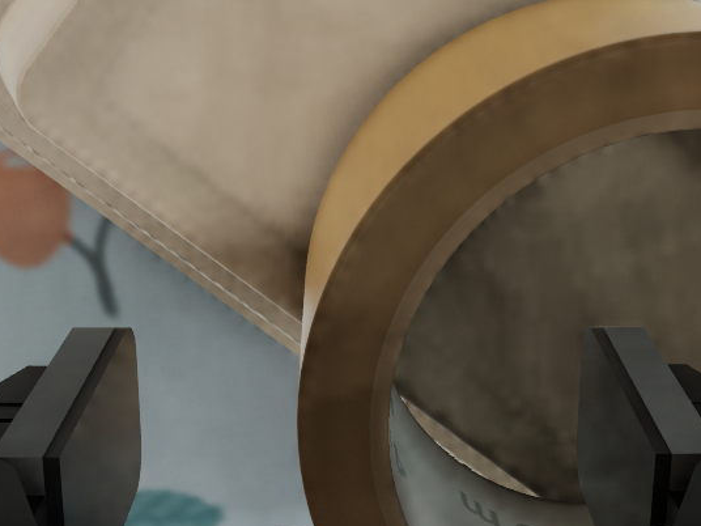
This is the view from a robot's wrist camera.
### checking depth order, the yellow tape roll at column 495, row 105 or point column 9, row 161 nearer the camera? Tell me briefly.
Closer: the yellow tape roll at column 495, row 105

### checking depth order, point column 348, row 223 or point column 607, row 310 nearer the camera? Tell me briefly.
Closer: point column 348, row 223

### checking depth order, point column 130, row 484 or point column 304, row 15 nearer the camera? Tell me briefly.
Closer: point column 130, row 484

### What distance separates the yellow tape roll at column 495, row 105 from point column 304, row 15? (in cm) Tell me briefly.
roughly 5.6 centimeters

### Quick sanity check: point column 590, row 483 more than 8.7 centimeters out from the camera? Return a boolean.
true

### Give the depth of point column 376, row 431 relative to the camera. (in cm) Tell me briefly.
About 15.1 centimeters from the camera.

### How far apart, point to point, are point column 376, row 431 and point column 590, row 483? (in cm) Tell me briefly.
Best guess: 2.7 centimeters.

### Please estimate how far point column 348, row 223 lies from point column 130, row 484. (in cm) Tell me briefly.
Best guess: 4.2 centimeters.

